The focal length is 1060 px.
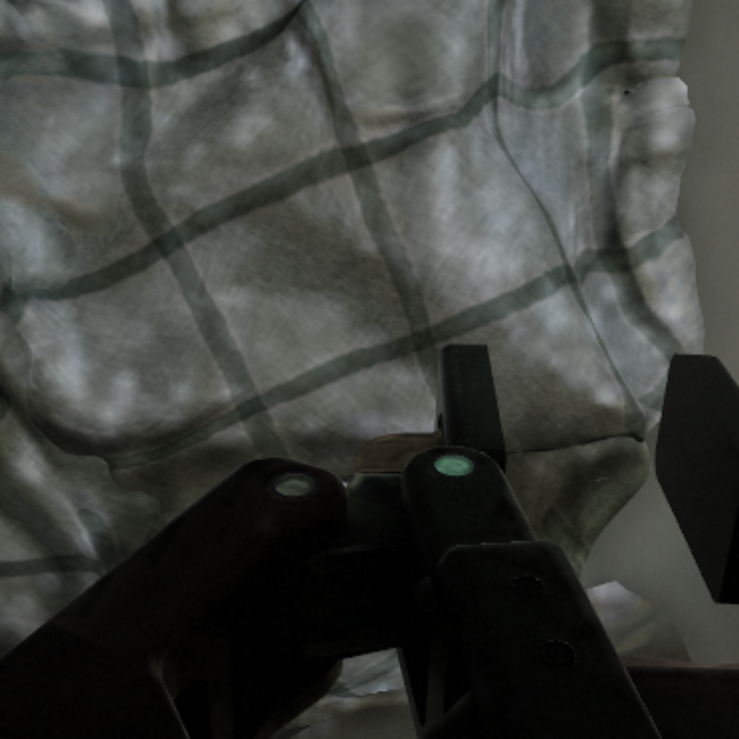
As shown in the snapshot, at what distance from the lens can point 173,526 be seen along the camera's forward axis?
0.359 feet

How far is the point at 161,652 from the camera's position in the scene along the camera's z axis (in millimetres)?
93

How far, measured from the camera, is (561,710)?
0.081 meters

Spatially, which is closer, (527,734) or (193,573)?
(527,734)

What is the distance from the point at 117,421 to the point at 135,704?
0.121 m

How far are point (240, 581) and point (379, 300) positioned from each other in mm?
99

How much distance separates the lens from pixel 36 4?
0.537ft

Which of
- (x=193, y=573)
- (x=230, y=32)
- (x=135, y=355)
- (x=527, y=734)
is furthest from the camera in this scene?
(x=135, y=355)

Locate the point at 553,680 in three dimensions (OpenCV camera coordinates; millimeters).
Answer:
(15, 25, 84)

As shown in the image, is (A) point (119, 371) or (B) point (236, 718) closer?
(B) point (236, 718)

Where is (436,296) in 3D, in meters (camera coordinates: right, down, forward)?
(0.013, -0.014, 0.197)

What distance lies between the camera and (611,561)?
0.253 meters

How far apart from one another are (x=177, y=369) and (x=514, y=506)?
0.321 feet

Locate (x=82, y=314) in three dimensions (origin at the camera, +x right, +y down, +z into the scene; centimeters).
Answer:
(-5.2, -1.0, 19.1)

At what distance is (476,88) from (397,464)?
3.00 inches

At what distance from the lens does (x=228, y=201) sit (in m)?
0.183

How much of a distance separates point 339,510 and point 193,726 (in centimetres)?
2.7

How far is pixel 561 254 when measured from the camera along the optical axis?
19.9 centimetres

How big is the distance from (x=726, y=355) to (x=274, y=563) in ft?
0.484

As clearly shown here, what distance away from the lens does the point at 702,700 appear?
92mm

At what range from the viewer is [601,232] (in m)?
0.203

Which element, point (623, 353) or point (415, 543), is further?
point (623, 353)

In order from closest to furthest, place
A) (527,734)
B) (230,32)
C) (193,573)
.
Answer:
(527,734)
(193,573)
(230,32)
